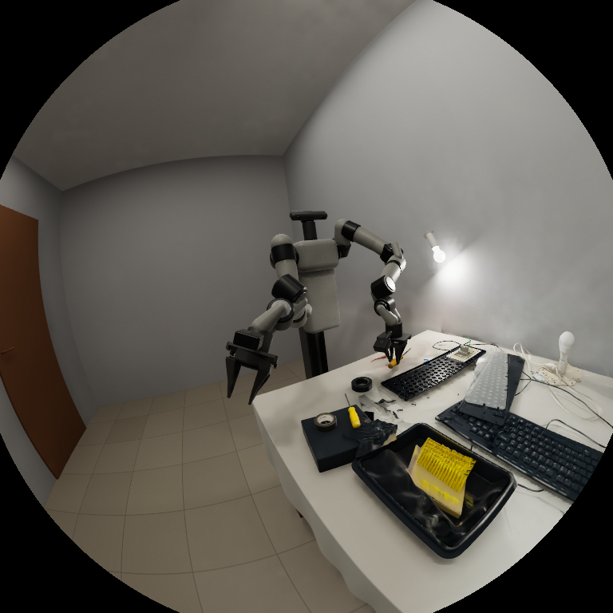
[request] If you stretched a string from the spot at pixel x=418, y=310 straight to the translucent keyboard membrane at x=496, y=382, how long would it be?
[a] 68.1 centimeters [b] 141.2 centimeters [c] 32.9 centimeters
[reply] [a]
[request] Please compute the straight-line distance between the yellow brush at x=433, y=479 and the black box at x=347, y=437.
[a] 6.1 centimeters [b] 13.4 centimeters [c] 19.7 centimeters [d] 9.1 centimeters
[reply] [c]
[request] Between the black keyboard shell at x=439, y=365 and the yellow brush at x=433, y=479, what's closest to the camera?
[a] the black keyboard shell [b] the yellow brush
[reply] [b]
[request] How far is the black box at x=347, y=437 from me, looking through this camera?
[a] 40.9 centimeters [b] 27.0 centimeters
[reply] [a]
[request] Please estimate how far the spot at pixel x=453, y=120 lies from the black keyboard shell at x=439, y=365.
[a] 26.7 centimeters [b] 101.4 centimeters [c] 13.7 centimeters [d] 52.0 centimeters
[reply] [b]
